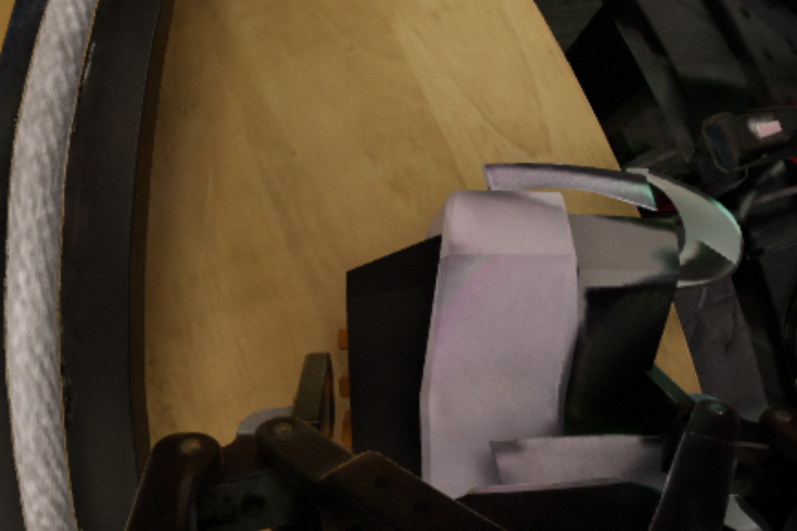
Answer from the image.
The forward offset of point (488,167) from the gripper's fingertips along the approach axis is 0.007 metres.
